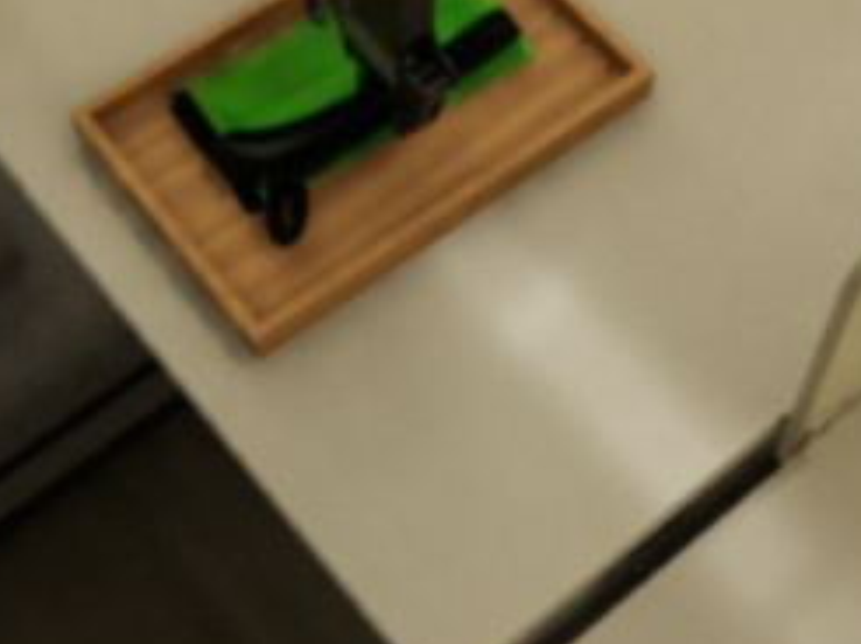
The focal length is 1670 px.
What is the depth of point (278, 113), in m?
0.981
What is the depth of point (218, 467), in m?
1.792
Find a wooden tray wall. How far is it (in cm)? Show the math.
Position in the image: (334, 285)
Edge pixels: (249, 348), (643, 82)
Size in pixels = sqrt((643 - 249)^2 + (348 - 82)^2) = 475 px
True size ≈ 28.3 cm
Distance from the camera = focal length * true size / size in pixels = 1670 * 28.3 / 475 = 99.5 cm
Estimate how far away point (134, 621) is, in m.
1.711
